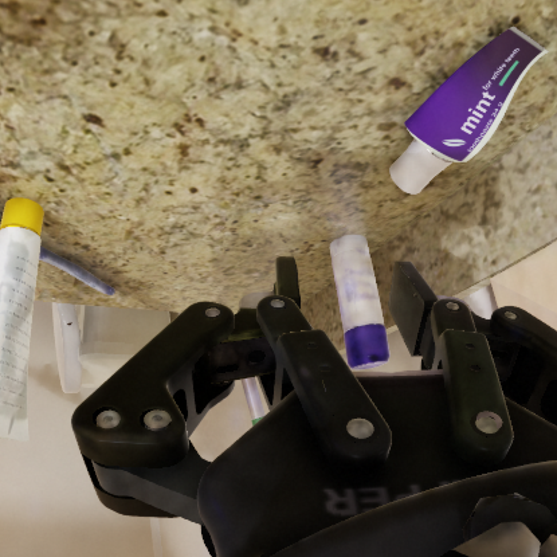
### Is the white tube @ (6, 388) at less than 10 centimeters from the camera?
no

